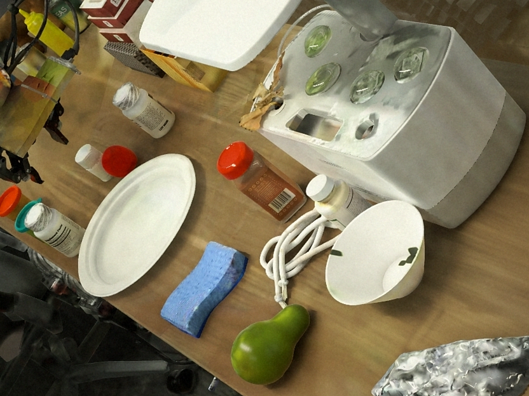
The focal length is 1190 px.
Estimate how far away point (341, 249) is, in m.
1.228
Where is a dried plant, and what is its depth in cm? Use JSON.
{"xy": [275, 106], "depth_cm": 127.8}
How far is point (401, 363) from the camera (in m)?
1.140
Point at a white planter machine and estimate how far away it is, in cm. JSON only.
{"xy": [455, 172], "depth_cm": 115.8}
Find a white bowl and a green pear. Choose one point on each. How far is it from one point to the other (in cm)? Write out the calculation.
White bowl: at (383, 271), depth ≈ 122.9 cm
Green pear: at (257, 348), depth ≈ 121.3 cm
Offset across the image ≈ 15.0 cm
Depth offset = 122.9 - 121.3 = 1.6 cm
Distance = √(offset across the image² + depth offset²) = √(15.0² + 1.6²) = 15.1 cm
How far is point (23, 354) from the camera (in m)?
2.860
